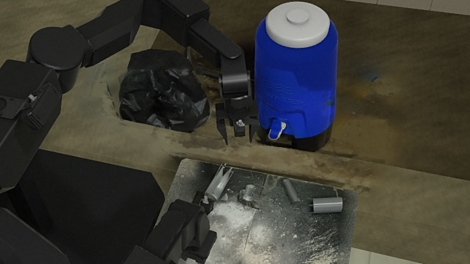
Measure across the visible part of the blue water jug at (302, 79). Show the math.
Physical span ≈ 23.8 cm
Opposite edges: (254, 78), (336, 81)
Span in pixels = √((336 - 254)² + (81 - 78)²) = 82 px
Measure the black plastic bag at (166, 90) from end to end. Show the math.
Physical span ≈ 26.8 cm
Opposite edges: (119, 92), (203, 89)
Span in pixels = √((203 - 119)² + (92 - 89)²) = 84 px
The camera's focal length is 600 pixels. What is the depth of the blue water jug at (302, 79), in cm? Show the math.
Distance from the camera = focal length · physical span / span in pixels = 600 · 23.8 / 82 = 174.1 cm
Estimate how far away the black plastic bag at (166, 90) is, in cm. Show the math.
Distance from the camera = focal length · physical span / span in pixels = 600 · 26.8 / 84 = 191.4 cm
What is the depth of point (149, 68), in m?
1.797
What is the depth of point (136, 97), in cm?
190.4
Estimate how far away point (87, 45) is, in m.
1.334
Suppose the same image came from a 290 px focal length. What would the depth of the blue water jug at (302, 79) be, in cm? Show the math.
Distance from the camera = focal length · physical span / span in pixels = 290 · 23.8 / 82 = 84.2 cm
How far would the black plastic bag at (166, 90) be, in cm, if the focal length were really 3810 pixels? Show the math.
Distance from the camera = focal length · physical span / span in pixels = 3810 · 26.8 / 84 = 1215.6 cm
